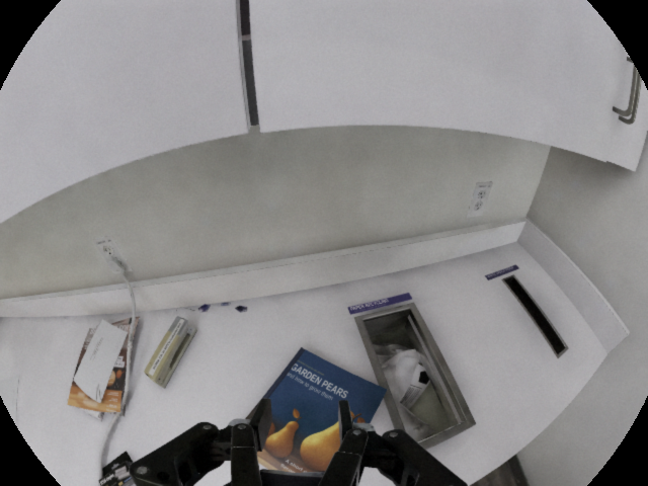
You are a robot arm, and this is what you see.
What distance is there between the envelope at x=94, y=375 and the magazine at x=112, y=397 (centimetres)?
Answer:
I get 9.8 cm.
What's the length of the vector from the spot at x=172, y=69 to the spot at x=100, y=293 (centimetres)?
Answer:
I get 74.7 cm.
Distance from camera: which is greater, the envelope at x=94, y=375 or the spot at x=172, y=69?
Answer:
I think the envelope at x=94, y=375.
